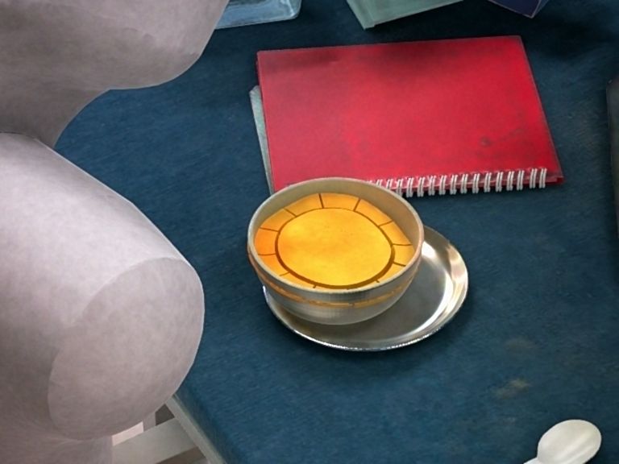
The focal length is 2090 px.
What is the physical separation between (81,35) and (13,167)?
0.07m

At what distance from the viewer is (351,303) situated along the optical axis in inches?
53.66

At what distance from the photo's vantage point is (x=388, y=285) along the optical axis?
1366mm

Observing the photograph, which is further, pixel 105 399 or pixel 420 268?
pixel 420 268

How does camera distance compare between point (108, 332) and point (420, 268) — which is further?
point (420, 268)

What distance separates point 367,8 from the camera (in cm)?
167.7

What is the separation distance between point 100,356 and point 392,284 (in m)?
0.50

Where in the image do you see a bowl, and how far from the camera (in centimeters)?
(348, 187), 144.4 centimeters

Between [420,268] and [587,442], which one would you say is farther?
[420,268]

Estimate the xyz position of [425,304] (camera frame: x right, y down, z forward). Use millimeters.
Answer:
(79, 49, 1430)

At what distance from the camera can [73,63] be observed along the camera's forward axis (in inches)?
36.54

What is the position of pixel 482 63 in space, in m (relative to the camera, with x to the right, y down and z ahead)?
(0.134, -0.131, 1.620)

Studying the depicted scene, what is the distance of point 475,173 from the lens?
4.991 ft

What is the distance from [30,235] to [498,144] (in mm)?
701

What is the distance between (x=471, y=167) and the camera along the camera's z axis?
152.6 cm

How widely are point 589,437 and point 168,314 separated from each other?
0.50 meters

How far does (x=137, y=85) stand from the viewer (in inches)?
37.53

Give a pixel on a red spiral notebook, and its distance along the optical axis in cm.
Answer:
(462,109), 157.7 cm

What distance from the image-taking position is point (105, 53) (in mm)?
920
